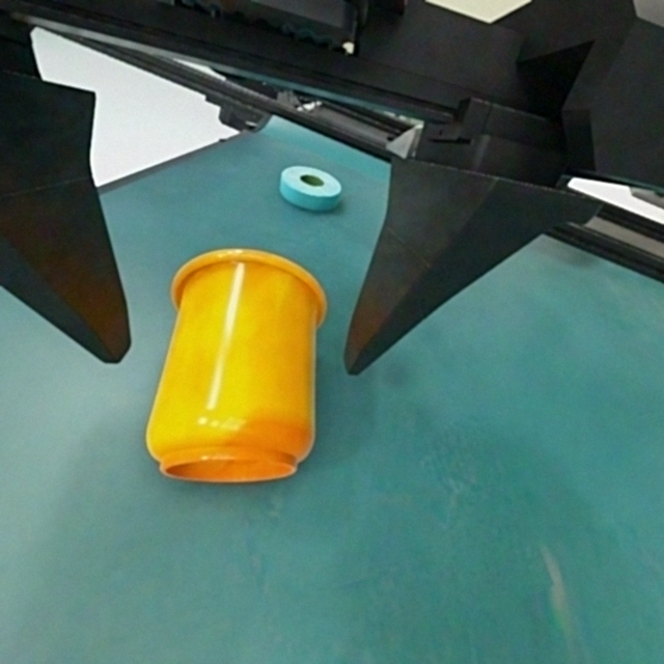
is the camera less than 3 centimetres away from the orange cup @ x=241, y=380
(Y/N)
N
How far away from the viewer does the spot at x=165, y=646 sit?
7.9 centimetres
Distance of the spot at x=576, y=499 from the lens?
13.5 centimetres
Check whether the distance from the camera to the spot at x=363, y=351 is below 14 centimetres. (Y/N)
Y
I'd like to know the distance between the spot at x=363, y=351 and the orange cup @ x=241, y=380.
3.8 centimetres
